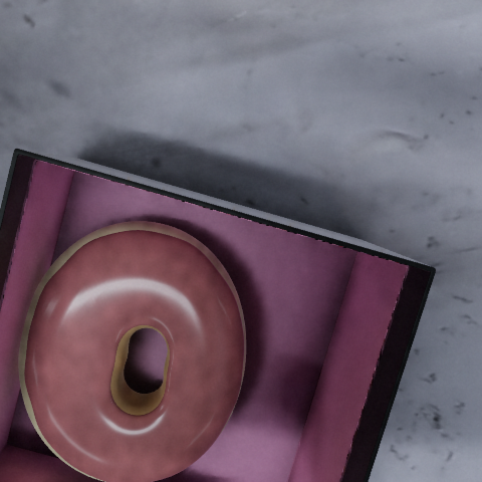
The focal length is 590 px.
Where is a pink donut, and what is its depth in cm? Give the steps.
Location: (189, 284)
Endpoints: (19, 351), (246, 351)
Size in the image = 246 - 19 = 227 px
True size ≈ 8.3 cm
Distance = focal length × true size / size in the image = 590 × 8.3 / 227 = 21.6 cm
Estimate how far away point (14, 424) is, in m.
0.24
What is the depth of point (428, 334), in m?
0.25
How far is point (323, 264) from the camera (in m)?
0.24
